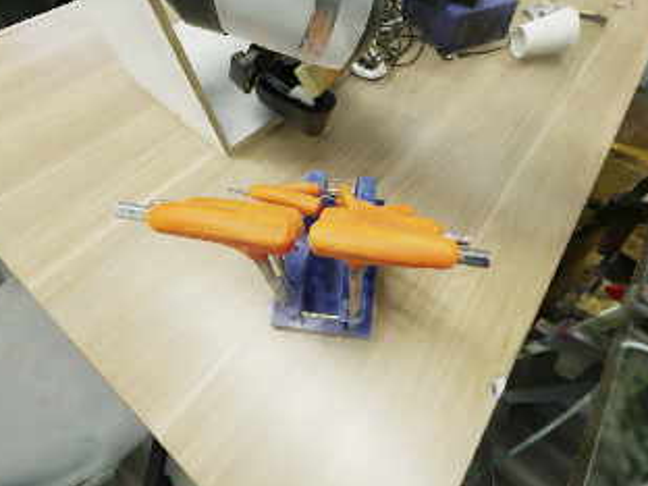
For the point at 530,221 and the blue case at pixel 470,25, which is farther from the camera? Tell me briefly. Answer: I'd go with the blue case at pixel 470,25.
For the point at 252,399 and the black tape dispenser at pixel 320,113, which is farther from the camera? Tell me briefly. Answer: I'd go with the black tape dispenser at pixel 320,113.
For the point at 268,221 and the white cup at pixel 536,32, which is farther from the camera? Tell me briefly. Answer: I'd go with the white cup at pixel 536,32.
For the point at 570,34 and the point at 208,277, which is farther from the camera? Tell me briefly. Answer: I'd go with the point at 570,34.
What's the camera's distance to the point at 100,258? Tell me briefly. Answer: I'd estimate 48.1 centimetres.
